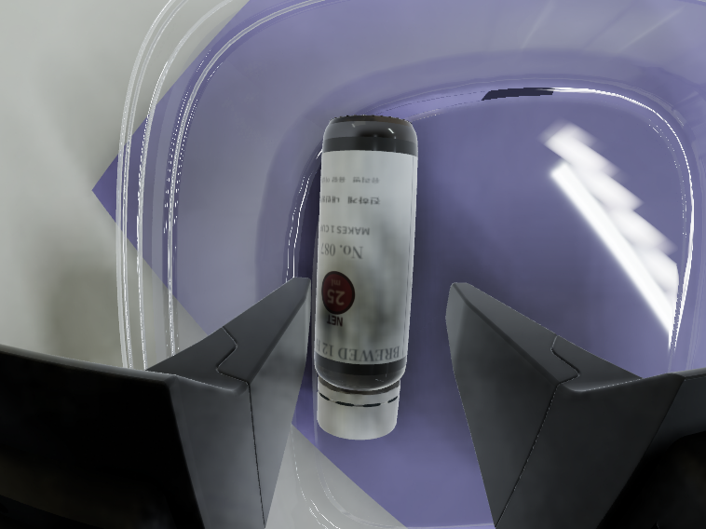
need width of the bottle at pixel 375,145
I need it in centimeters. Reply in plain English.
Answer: The true width of the bottle at pixel 375,145 is 2.3 cm.
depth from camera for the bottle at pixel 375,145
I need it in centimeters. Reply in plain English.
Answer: From the lens, the bottle at pixel 375,145 is about 10.4 cm away.
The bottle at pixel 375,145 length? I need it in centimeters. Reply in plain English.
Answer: The maximum extent of the bottle at pixel 375,145 is roughly 6.5 cm.
